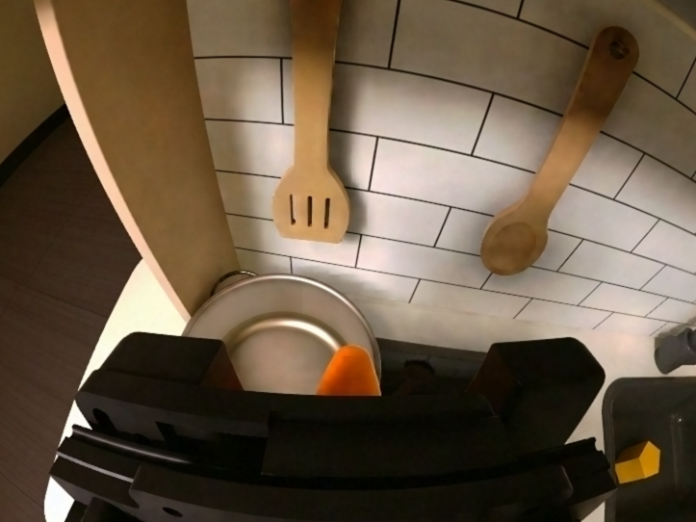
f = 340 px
Is the wooden slotted spatula near (306, 167) nearer than 34 cm to the camera or not?
1) No 2) Yes
-> 2
When you look at this picture and think about how far things are from the camera, which would you say is nearer, the wooden spoon near (502, 248) or the yellow block near (635, 456)?
1) the wooden spoon 2) the yellow block
-> 1
between the spot at (692, 390) and the spot at (336, 62) which is further from camera
1) the spot at (692, 390) 2) the spot at (336, 62)
-> 1
